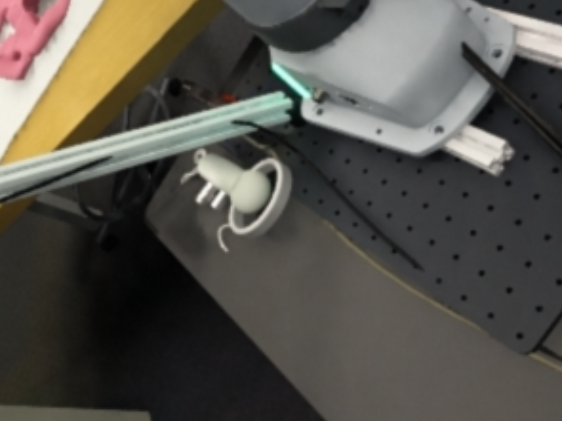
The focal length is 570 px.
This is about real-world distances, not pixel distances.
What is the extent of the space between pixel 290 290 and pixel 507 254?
22.1 cm

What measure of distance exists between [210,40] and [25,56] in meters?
1.43

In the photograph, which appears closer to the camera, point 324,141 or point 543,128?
point 543,128

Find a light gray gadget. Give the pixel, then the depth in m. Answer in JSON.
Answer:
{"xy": [233, 180], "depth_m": 0.655}

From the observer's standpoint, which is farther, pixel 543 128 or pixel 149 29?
pixel 149 29

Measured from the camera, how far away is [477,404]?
49.2 cm

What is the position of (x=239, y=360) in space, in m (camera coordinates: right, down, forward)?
(-0.130, 0.437, 1.683)

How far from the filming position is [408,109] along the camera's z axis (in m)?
0.51

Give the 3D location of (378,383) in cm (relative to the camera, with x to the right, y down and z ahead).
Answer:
(8.5, 15.7, 54.2)

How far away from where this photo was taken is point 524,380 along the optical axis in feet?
1.57

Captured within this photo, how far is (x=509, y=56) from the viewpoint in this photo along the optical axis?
0.52m

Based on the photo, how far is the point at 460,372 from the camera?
1.662 feet

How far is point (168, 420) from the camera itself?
176.7cm

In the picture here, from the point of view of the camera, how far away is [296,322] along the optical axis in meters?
0.61

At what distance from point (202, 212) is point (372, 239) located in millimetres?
251

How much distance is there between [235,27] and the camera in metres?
2.12

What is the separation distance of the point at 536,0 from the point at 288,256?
0.34 metres
